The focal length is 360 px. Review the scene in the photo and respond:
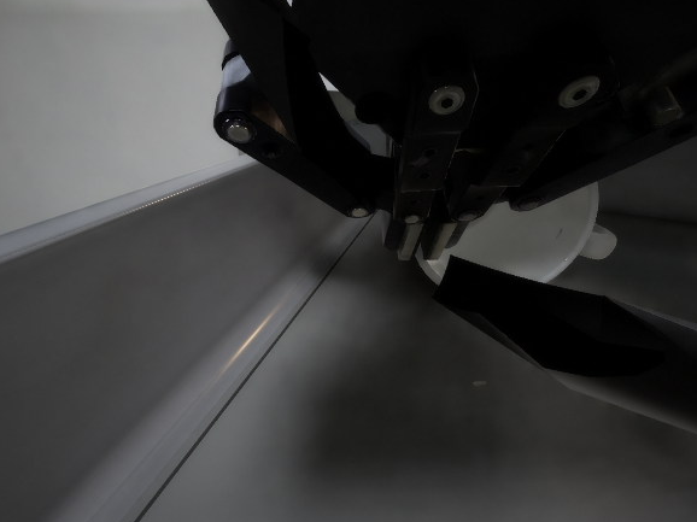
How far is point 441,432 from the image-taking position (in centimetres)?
11.6

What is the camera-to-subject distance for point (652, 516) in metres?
0.098

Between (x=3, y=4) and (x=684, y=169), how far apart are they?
498 millimetres

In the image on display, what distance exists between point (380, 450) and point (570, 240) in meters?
0.129

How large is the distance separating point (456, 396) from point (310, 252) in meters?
0.110

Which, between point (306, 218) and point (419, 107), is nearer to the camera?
point (419, 107)

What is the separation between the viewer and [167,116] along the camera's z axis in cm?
20.6

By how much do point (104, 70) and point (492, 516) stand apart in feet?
0.921

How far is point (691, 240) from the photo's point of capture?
0.907ft

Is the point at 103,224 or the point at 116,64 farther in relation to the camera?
the point at 116,64

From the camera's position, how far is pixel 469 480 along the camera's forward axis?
0.103m

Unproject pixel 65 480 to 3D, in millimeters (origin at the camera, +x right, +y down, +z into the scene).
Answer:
(-66, 51, 81)

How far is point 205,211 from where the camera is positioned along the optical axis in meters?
0.117

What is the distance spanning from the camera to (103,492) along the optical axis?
89mm

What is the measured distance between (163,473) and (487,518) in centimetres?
8.8

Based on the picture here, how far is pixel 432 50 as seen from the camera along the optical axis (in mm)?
67

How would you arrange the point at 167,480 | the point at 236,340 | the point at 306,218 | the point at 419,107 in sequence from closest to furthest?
the point at 419,107, the point at 167,480, the point at 236,340, the point at 306,218

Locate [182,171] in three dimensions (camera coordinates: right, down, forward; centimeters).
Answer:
(-10.5, -5.7, 22.0)

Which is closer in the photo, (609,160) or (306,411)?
(609,160)

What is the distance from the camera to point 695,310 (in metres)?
0.190

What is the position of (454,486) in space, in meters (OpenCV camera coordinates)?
(0.029, 0.063, 0.101)

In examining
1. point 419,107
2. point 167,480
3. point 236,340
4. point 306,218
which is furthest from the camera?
point 306,218

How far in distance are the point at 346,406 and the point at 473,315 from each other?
115mm
